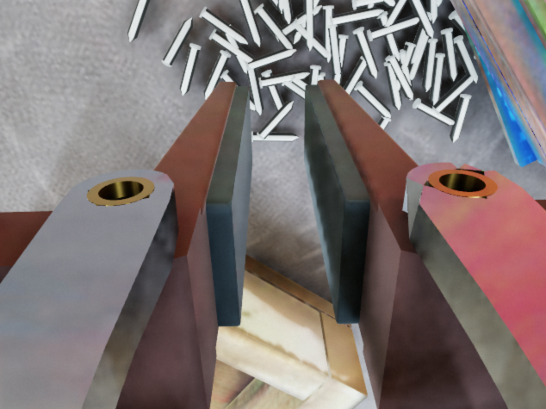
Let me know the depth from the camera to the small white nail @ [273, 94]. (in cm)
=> 12 centimetres
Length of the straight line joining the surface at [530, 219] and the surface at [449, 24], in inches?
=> 4 inches
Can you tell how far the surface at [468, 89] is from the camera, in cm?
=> 13 centimetres
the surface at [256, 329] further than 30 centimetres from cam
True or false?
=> False
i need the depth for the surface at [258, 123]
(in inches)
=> 5 inches
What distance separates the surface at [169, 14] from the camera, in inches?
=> 5 inches
